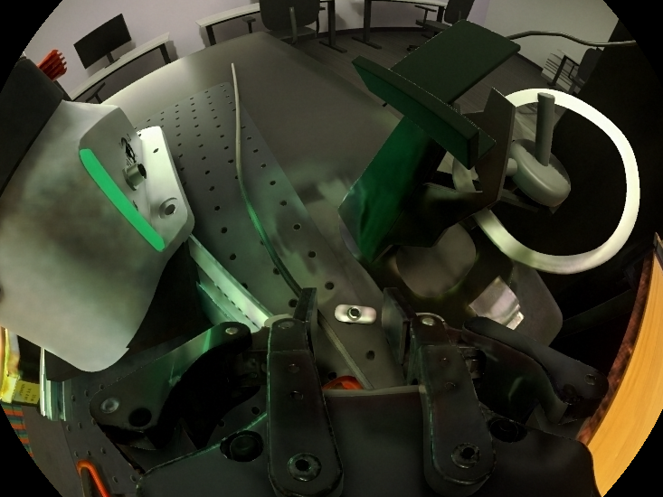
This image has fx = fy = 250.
The vector from the slot nut seen at (x=341, y=314) to the point at (x=206, y=175) has a length of 17.3 centimeters.
Of the pair the point at (x=120, y=182) and the point at (x=206, y=175), the one farther out is the point at (x=206, y=175).
From the lens, the slot nut seen at (x=341, y=314) is about 14.7 centimeters away.
The camera is separated from the point at (x=131, y=208) by 9.9 centimeters.
The distance from the camera to the point at (x=174, y=260) is 13.1 centimeters.
From where the picture was taken, the point at (x=524, y=235) is about 57.3 centimeters away.
Given the point at (x=613, y=237) and the point at (x=388, y=378), the farther one from the lens is the point at (x=388, y=378).
